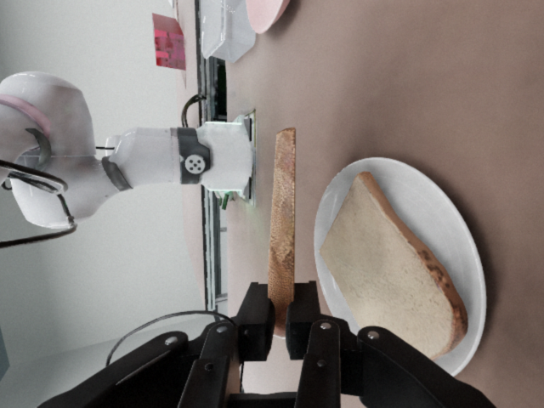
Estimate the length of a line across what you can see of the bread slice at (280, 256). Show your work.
Physical span ≈ 14.3 cm
Endpoints: (280, 338), (282, 130)
Span in the image = √((282 − 280)² + (338 − 130)²) = 208 px
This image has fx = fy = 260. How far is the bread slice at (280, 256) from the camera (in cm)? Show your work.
Depth = focal length × physical span ÷ span in the image = 260 × 14.3 ÷ 208 = 17.9 cm
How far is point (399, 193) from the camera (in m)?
0.215
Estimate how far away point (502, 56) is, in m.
0.149
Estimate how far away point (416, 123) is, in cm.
20.1
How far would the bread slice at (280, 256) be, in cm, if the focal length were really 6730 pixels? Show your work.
Depth = focal length × physical span ÷ span in the image = 6730 × 14.3 ÷ 208 = 462.7 cm
